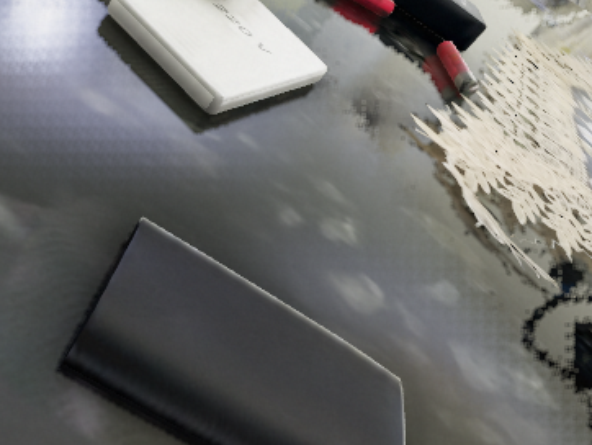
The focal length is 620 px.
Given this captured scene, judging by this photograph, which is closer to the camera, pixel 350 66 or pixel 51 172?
pixel 51 172

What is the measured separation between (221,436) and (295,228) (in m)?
0.074

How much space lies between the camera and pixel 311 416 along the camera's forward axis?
119 mm

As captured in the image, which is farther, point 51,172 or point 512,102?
point 512,102

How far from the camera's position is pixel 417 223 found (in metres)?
0.218

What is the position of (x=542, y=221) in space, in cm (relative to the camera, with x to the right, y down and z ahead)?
(11.0, 0.0, 29.5)

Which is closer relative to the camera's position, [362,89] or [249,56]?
[249,56]

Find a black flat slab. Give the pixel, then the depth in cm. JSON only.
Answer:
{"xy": [151, 336], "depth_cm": 10.8}

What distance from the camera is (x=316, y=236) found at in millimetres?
175

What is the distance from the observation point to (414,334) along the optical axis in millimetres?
172

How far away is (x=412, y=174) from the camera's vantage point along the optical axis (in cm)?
24.4

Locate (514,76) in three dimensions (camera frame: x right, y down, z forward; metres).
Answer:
(0.152, -0.103, 0.457)

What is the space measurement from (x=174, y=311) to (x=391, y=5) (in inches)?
11.52

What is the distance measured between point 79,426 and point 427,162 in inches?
7.65

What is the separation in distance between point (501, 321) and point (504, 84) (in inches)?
10.07

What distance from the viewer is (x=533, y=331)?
217 mm

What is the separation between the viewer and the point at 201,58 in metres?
0.186

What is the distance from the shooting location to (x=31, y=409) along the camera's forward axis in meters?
0.093
